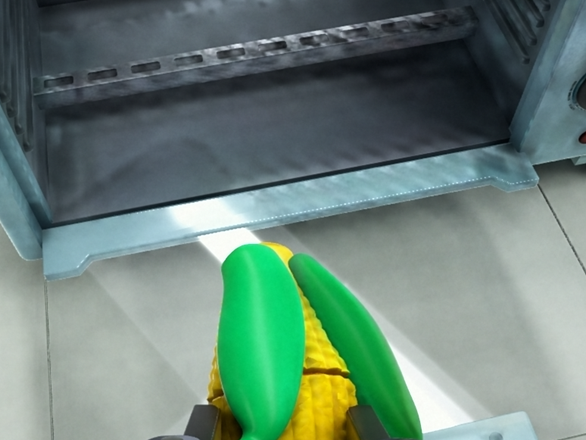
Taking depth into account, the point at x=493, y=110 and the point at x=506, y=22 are 48 millimetres apart.
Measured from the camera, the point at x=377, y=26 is 386 millimetres away.
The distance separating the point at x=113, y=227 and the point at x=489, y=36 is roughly 218 millimetres.
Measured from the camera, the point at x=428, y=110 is 385 millimetres away.
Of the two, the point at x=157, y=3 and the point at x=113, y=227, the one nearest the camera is the point at x=113, y=227.
